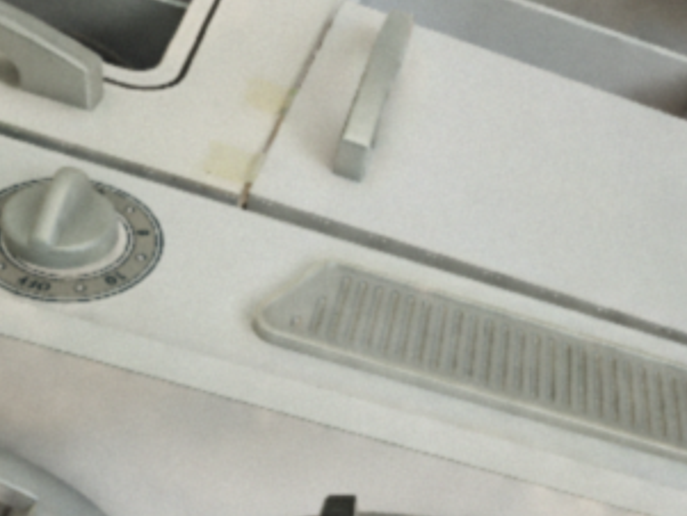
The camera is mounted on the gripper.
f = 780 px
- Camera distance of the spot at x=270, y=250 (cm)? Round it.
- Somewhere near 28 centimetres.
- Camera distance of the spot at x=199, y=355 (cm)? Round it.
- Somewhere near 24 centimetres.
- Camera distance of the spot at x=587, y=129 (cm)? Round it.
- Somewhere near 40 centimetres.
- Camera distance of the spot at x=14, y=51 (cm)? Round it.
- Somewhere near 30 centimetres.
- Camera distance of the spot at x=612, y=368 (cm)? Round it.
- Somewhere near 27 centimetres.
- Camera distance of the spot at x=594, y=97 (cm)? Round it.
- Somewhere near 42 centimetres.
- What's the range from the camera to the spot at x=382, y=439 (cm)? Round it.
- It's 23 centimetres away.
